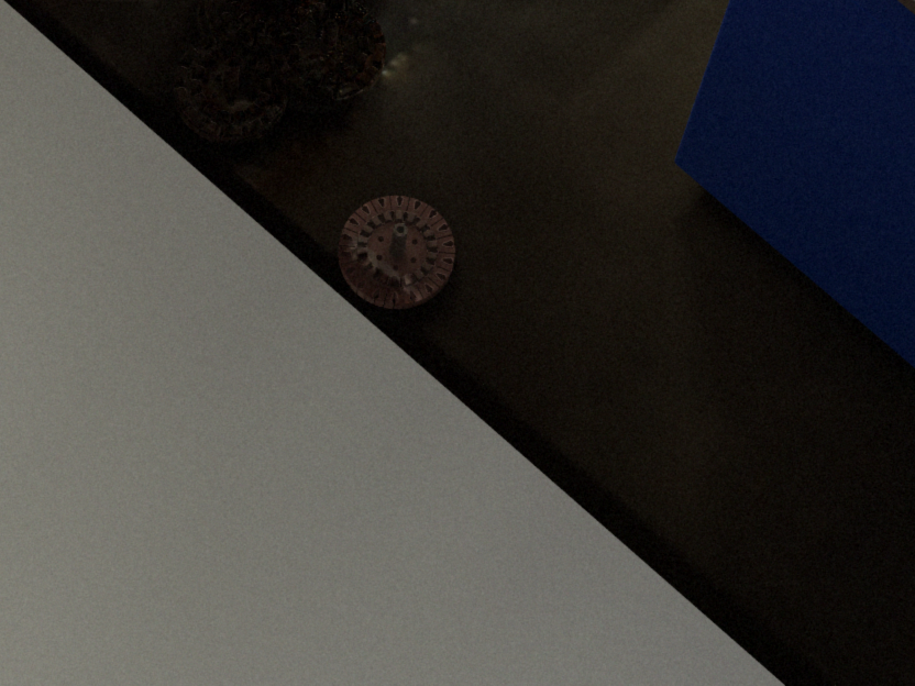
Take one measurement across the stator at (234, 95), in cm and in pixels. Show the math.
Real size ≈ 13.0 cm
Endpoints: (176, 68), (280, 117)
Size in pixels = sqrt((280 - 176)^2 + (117 - 68)^2) = 115 px
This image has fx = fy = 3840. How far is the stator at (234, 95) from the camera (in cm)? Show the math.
Distance = focal length * real size / size in pixels = 3840 * 13.0 / 115 = 434.1 cm
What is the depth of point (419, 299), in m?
4.27
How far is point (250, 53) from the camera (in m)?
4.34
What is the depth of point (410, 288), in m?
4.27
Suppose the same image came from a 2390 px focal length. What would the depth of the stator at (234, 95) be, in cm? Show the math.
Distance = focal length * real size / size in pixels = 2390 * 13.0 / 115 = 270.2 cm
